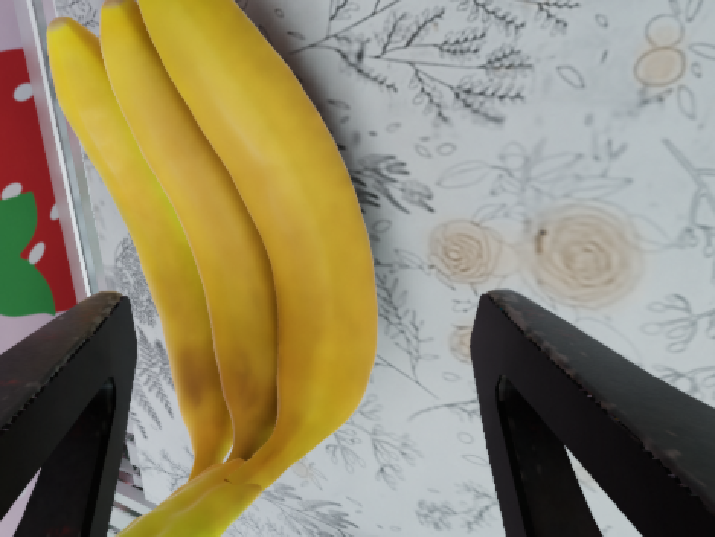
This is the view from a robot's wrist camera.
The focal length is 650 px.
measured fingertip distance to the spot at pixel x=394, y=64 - 15.8cm
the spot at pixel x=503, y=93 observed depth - 21.7cm
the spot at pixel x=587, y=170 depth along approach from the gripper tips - 11.2cm
